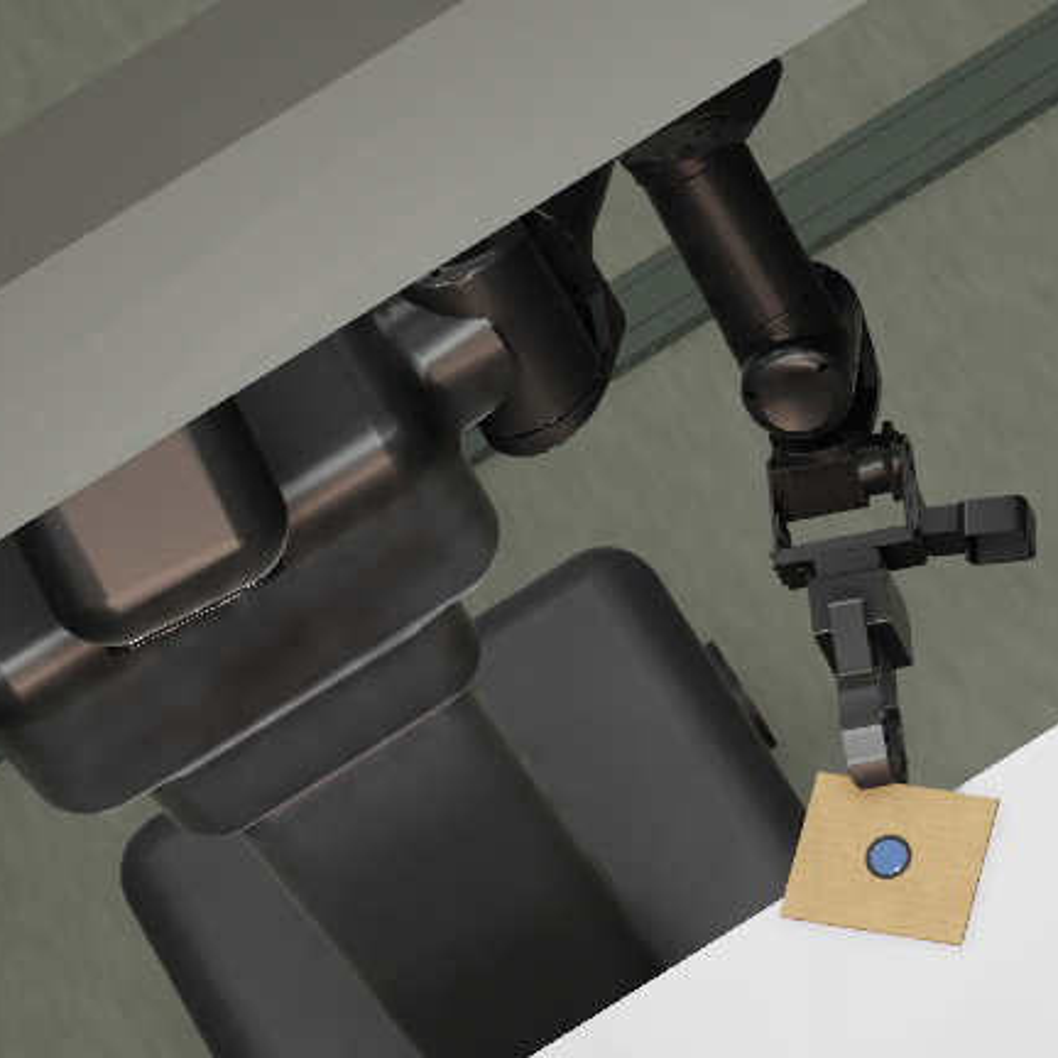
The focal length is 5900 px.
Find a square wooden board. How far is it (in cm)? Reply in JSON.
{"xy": [851, 843], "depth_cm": 388.6}
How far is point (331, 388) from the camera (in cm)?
350.5
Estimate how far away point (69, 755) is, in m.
3.554
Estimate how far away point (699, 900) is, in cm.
436.2
